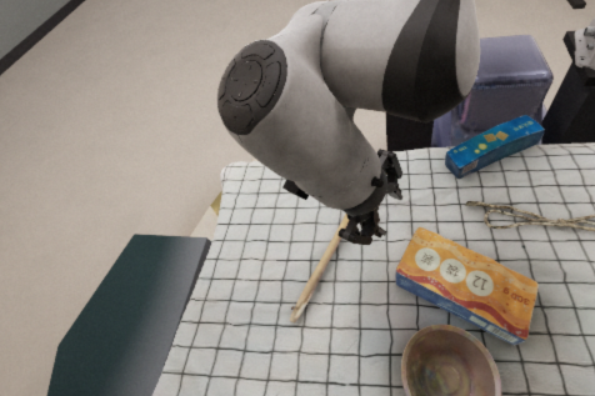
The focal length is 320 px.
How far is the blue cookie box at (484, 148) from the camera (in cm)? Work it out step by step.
Real span ≈ 21.2 cm
Edges: (446, 166), (539, 124)
Apparent span = √((539 − 446)² + (166 − 124)²) = 102 px
Depth = focal length × real span / apparent span = 320 × 21.2 / 102 = 66.5 cm
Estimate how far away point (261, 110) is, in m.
0.22
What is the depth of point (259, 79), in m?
0.22
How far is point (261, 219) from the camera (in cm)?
67.1
